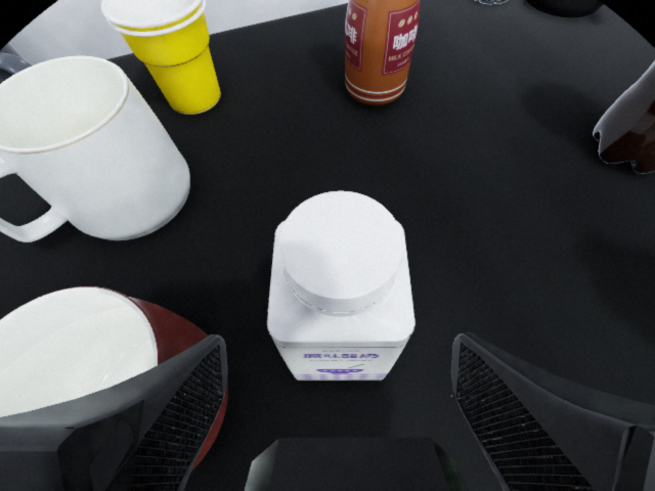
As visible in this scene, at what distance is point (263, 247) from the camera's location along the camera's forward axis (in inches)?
9.89

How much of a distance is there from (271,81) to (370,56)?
11.7 cm

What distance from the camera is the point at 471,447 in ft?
0.61

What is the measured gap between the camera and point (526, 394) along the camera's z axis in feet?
0.26

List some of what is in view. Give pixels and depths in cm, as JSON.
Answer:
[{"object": "yellow paper cup", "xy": [164, 59], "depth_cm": 26.7}, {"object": "white yogurt carton", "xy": [344, 322], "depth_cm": 11.6}, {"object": "white cup", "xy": [71, 134], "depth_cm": 25.5}, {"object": "orange coffee bottle", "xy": [374, 46], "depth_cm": 26.3}]

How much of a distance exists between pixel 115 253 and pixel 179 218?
51mm

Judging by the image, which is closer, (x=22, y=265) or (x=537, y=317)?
(x=537, y=317)

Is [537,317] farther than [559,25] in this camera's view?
No

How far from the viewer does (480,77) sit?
13.31 inches

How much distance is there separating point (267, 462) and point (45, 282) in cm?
28.7

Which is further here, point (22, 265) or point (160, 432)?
point (22, 265)

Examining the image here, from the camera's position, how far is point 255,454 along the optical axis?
188 millimetres

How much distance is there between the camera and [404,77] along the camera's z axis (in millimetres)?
298

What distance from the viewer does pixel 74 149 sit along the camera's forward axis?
18.5 centimetres

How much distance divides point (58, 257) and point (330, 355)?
231 millimetres

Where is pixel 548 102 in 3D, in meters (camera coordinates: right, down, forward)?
(0.209, -0.135, 0.318)

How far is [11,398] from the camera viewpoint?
0.506 ft

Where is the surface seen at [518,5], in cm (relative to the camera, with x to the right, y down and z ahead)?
(22.7, -28.5, 39.9)
